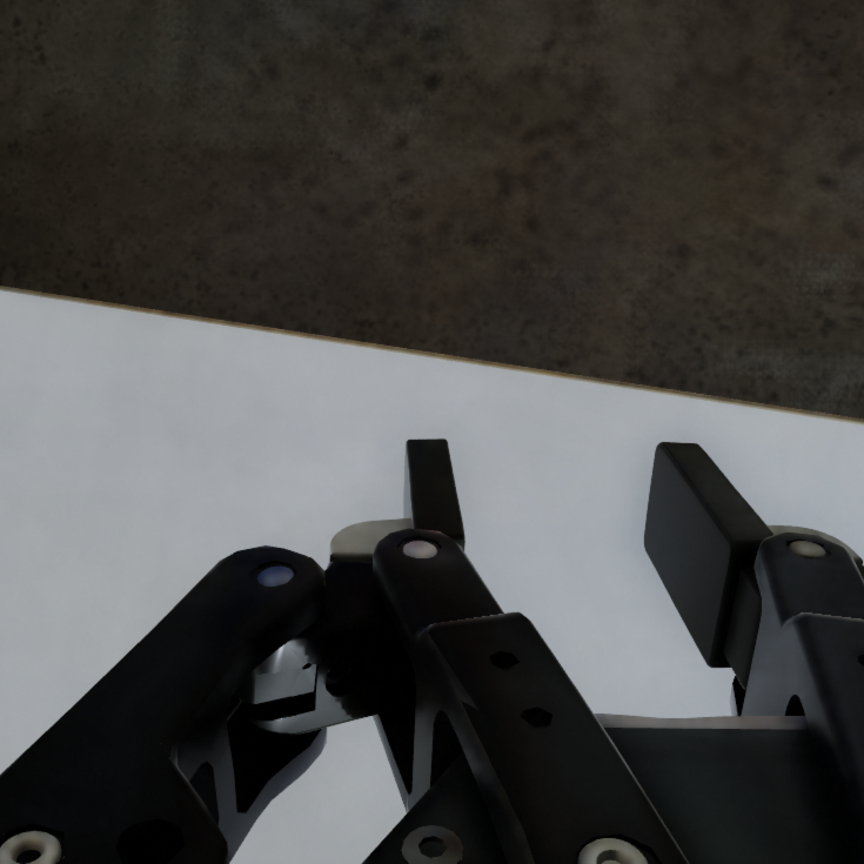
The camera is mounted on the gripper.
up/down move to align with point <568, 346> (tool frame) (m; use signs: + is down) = 0.11
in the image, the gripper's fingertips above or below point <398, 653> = above
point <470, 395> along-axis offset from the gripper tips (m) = 0.05
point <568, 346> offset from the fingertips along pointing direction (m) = 0.42
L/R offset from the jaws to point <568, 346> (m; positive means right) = 0.10
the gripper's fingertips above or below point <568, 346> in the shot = below
